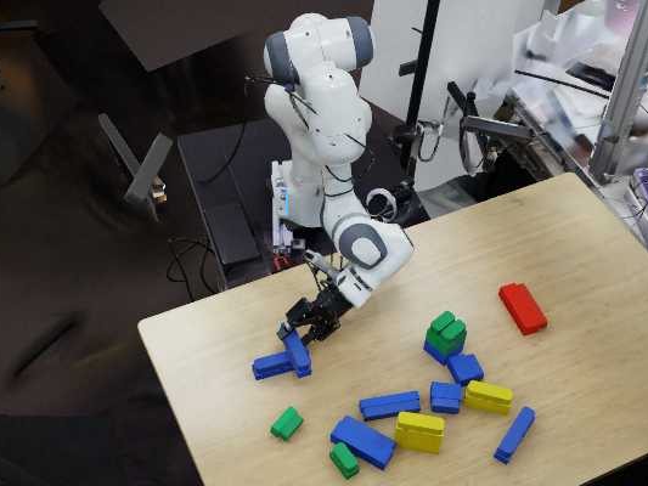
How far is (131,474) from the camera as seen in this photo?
269.0 cm

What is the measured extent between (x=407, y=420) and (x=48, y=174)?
7.068 ft

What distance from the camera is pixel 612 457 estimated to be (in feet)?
6.275

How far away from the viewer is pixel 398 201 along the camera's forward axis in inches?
96.53

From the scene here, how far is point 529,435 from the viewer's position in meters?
1.939

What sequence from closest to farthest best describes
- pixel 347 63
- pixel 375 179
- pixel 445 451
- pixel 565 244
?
pixel 347 63, pixel 445 451, pixel 565 244, pixel 375 179

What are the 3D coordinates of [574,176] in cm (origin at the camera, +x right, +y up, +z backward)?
(66.7, 17.7, -246.1)

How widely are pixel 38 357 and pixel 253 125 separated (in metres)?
1.054

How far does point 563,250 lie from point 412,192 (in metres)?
0.446

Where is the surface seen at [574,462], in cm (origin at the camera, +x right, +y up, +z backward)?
(51.6, -45.2, -190.2)

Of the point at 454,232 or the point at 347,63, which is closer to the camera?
the point at 347,63

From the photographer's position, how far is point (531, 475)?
6.163ft

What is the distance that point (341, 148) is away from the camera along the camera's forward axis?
69.64 inches

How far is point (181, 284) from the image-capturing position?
10.385 ft

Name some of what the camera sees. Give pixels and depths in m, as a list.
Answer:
- long blue block (300, 366): 1.943 m
- green block (341, 451): 1.854 m
- tall yellow block (409, 436): 1.868 m
- big blue block (360, 436): 1.887 m
- red block (535, 320): 2.101 m

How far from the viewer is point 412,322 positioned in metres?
2.124

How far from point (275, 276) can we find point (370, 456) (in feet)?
1.748

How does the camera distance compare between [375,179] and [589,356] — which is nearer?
[589,356]
